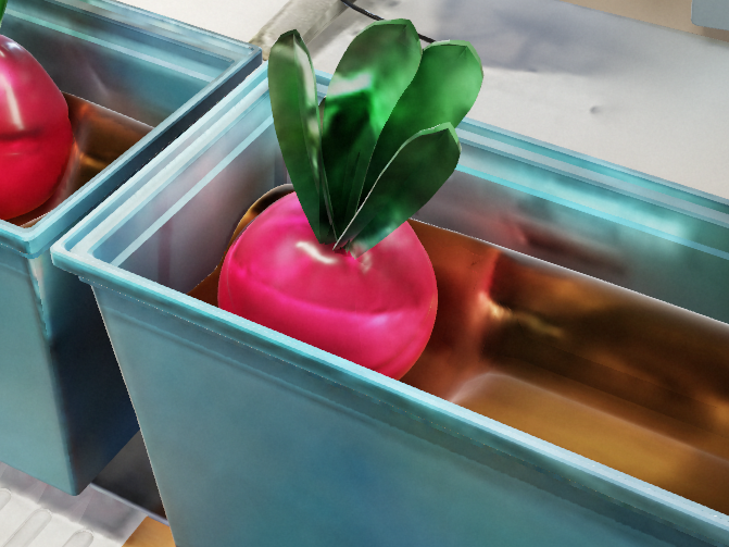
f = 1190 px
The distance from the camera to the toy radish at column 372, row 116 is 24.6 centimeters.
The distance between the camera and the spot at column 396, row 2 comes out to 186.7 centimeters.
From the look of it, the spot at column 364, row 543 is 29.9 centimeters from the camera.
